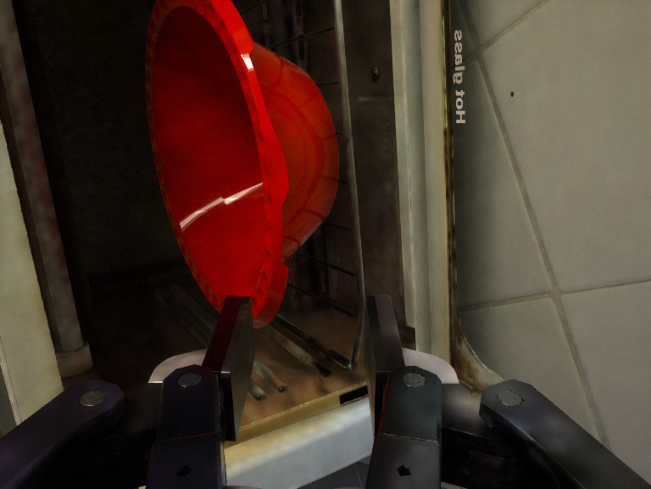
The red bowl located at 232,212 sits 14 cm from the gripper's fingertips.
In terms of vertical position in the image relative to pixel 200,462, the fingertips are further up.
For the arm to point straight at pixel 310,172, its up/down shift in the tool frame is 3 cm up.
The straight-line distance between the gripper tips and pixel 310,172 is 7 cm.
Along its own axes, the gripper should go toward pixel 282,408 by 1 cm to the left and 7 cm down.
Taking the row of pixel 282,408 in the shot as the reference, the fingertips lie above it.
